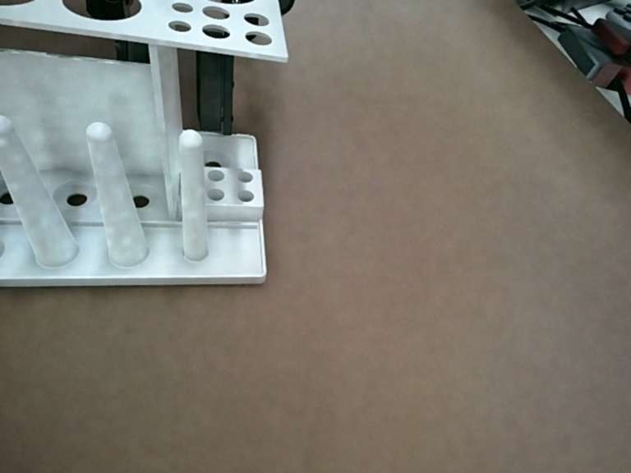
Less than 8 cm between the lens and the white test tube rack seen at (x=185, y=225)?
No

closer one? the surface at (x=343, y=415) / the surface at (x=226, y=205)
The surface at (x=343, y=415)

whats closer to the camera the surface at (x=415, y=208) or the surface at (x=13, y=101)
The surface at (x=13, y=101)

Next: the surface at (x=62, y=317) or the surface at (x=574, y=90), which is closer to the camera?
The surface at (x=62, y=317)

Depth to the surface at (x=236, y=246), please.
About 19.9 cm

